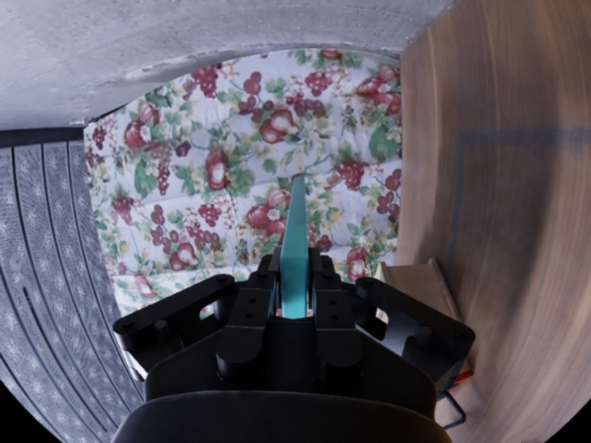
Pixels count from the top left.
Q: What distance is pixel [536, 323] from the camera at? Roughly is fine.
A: around 18 cm
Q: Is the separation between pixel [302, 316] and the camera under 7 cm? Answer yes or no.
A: no
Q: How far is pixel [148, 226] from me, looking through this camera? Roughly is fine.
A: around 66 cm
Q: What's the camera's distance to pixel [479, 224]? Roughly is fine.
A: around 31 cm
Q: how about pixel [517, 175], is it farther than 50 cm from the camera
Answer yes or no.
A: no
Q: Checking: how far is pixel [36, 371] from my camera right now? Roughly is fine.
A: around 70 cm
